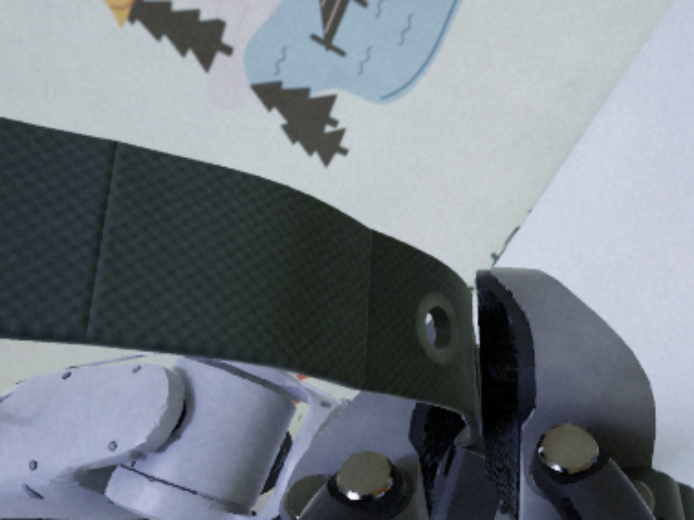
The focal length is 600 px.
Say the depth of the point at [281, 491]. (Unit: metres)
0.308
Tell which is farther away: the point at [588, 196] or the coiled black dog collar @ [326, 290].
point at [588, 196]
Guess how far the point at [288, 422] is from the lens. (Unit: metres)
0.367
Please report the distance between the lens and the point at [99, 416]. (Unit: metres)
0.342
